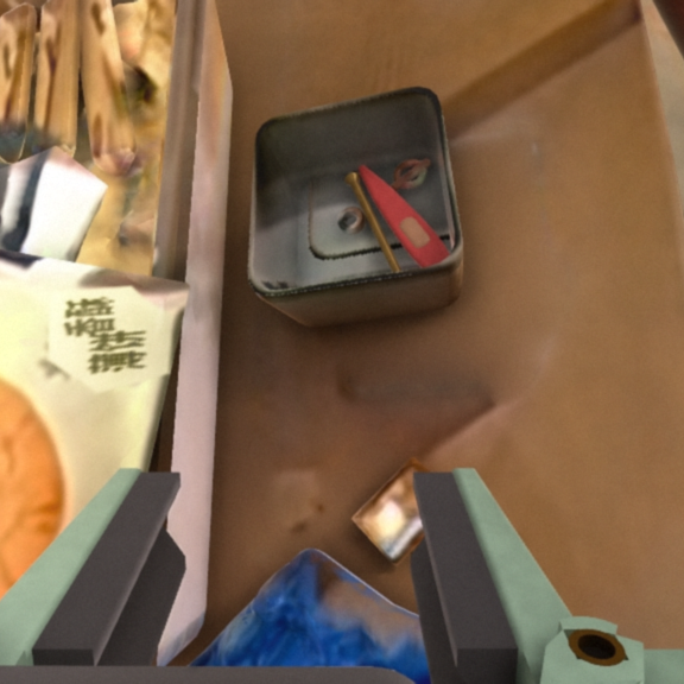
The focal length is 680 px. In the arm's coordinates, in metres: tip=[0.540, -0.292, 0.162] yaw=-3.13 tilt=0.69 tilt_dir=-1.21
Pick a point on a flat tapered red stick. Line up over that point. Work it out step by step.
Flat tapered red stick: at (405, 222)
Where the gripper would land: (409, 563)
Gap right in the image ≈ 0.005 m
Gap up in the image ≈ 0.140 m
Image right, in the arm's axes = (cos(yaw), sin(yaw)) = (cos(-3.13), sin(-3.13)) = (-1.000, -0.012)
Image up, in the arm's axes = (-sin(yaw), cos(yaw)) = (0.012, -1.000)
Move = gap right · image right + gap up · image up = 0.005 · (-1.000, -0.012) + 0.140 · (0.012, -1.000) = (-0.003, -0.140) m
Goal = tip + move = (0.540, -0.292) + (-0.003, -0.140) = (0.537, -0.432) m
Distance to move = √((-0.003)² + (-0.140)²) = 0.140 m
Lined up before the move (within 0.02 m)? 0.140 ≥ 0.02, so no
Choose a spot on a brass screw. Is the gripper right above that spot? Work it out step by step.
Brass screw: at (371, 217)
Where the gripper would land: (409, 563)
Gap right in the image ≈ -0.010 m
Gap up in the image ≈ 0.145 m
Image right, in the arm's axes = (cos(yaw), sin(yaw)) = (cos(-3.13), sin(-3.13)) = (-1.000, -0.012)
Image up, in the arm's axes = (-sin(yaw), cos(yaw)) = (0.012, -1.000)
Move = gap right · image right + gap up · image up = -0.010 · (-1.000, -0.012) + 0.145 · (0.012, -1.000) = (0.012, -0.145) m
Goal = tip + move = (0.540, -0.292) + (0.012, -0.145) = (0.552, -0.437) m
Distance to move = √(0.012² + (-0.145)²) = 0.145 m
Lined up (within 0.02 m)? 0.145 ≥ 0.02, so no
